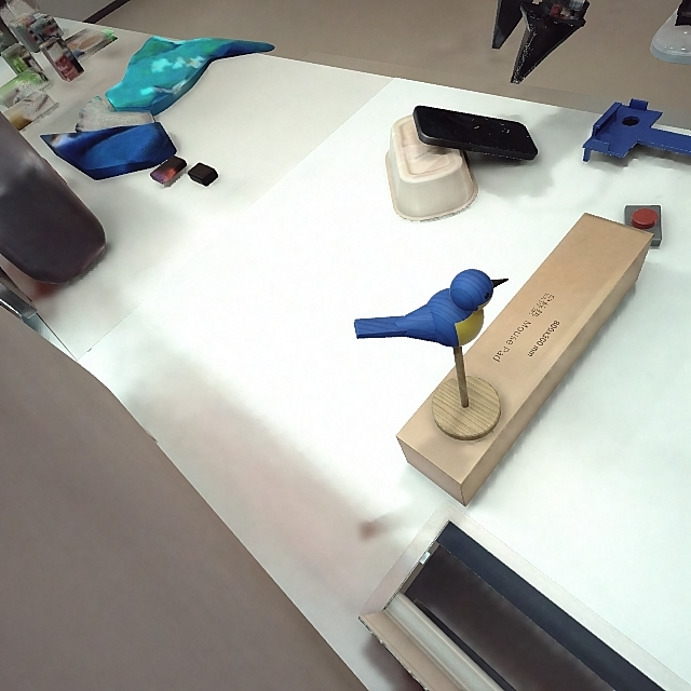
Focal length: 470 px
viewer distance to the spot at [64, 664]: 11.3 cm
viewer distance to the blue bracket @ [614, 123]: 58.1 cm
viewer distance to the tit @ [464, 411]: 37.1 cm
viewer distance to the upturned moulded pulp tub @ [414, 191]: 59.2 cm
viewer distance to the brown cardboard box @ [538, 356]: 39.1 cm
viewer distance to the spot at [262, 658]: 22.1 cm
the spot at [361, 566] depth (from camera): 40.0 cm
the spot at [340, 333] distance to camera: 54.6 cm
